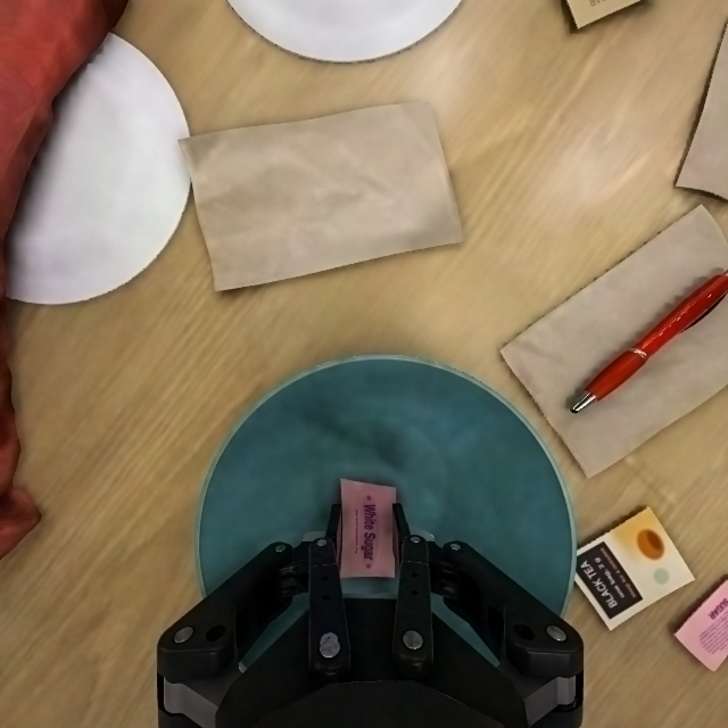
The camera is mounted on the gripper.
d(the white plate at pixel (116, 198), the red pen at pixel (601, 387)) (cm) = 33.0
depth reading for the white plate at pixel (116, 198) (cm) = 19.0
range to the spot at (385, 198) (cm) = 19.6
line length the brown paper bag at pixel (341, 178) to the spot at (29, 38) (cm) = 18.0
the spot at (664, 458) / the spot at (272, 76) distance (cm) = 37.0
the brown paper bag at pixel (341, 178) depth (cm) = 19.6
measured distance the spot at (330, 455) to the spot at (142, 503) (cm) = 13.3
